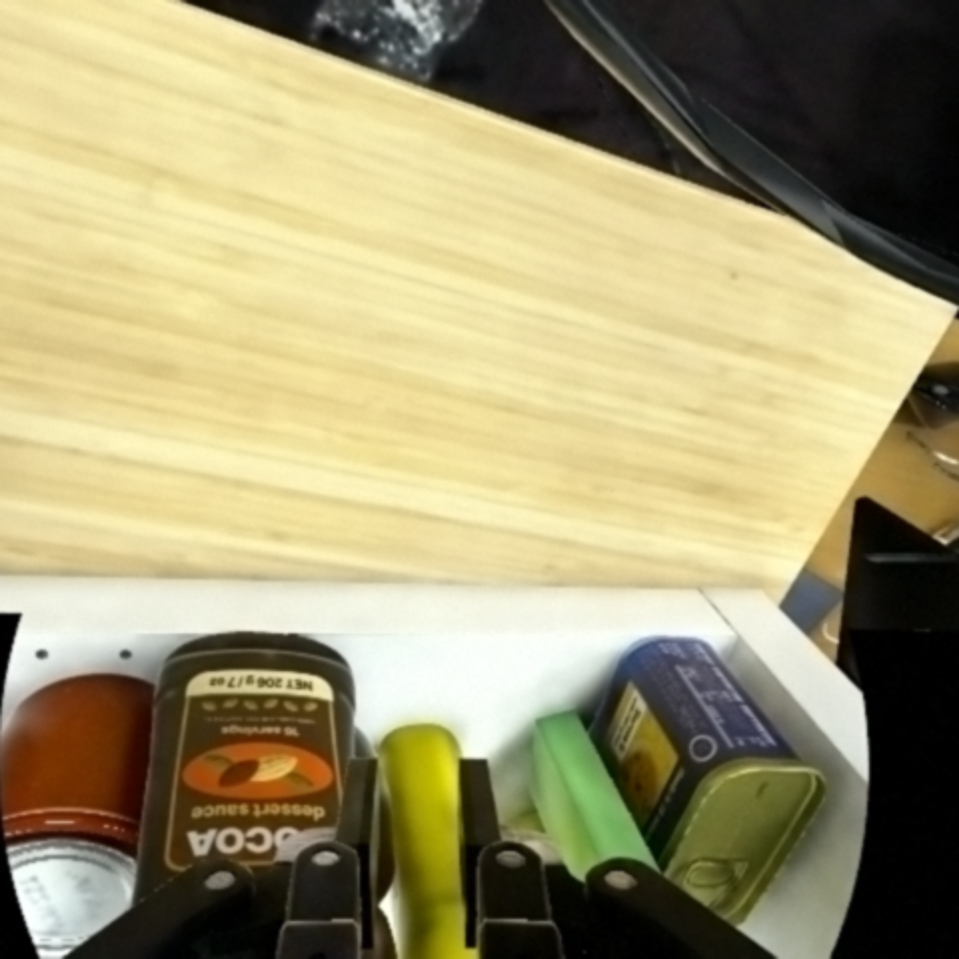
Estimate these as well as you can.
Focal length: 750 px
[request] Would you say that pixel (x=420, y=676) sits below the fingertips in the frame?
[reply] no
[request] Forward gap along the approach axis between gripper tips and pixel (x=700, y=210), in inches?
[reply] 5 in
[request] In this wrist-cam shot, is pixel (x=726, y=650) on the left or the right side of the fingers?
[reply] right
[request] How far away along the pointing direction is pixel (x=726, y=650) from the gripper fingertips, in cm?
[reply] 18 cm
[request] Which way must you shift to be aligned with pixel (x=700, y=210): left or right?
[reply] right
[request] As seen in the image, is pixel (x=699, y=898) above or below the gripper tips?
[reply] below
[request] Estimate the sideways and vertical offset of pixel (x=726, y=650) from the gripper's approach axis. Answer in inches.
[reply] right: 6 in; down: 1 in
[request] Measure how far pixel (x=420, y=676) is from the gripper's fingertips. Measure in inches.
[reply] 6 in
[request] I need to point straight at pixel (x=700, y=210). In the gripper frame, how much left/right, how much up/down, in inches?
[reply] right: 4 in; up: 7 in
